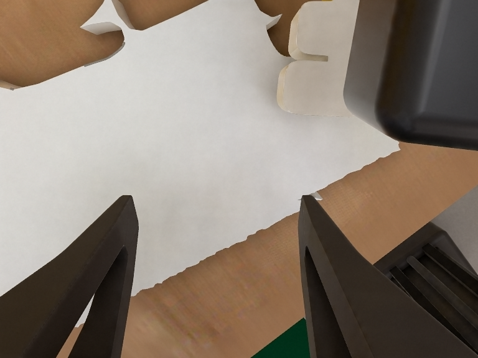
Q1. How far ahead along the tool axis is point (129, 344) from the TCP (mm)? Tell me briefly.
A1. The approach-axis offset between the TCP and point (129, 344) is 39 millimeters.

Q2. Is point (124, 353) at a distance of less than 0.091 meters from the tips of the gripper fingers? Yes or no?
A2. no

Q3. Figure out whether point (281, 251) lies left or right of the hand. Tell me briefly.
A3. Compared with the jaws, point (281, 251) is off to the right.

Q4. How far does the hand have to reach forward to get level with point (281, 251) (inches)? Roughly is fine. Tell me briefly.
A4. Measured along the approach axis, the fingertips are short of point (281, 251) by 3 inches.

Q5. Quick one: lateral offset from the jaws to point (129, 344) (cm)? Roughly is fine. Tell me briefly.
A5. The side-to-side move that centers the gripper on point (129, 344) is 6 centimeters to the left.

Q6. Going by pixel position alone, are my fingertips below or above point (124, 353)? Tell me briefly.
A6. In the camera image, the fingertips are above point (124, 353).

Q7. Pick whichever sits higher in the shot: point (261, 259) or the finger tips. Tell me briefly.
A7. The finger tips are higher in the shot.

